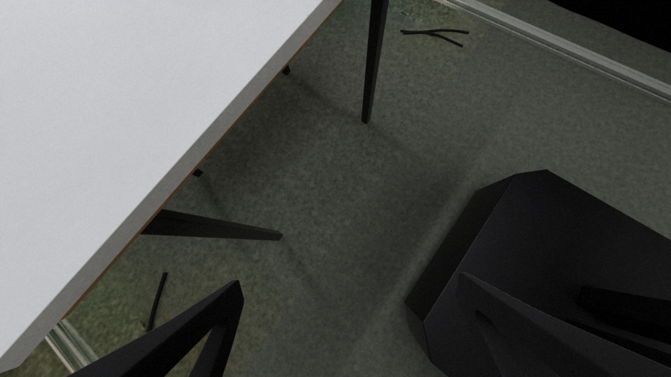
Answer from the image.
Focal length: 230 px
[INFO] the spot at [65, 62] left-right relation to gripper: Left.
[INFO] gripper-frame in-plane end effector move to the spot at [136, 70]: 0.209 m left; 0.107 m up.
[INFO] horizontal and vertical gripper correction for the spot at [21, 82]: 0.334 m left; 0.096 m up.
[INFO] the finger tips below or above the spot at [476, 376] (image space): Above.
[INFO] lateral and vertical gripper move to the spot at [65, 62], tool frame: 0.292 m left; 0.116 m up.
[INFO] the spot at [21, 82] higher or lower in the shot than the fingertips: Higher.
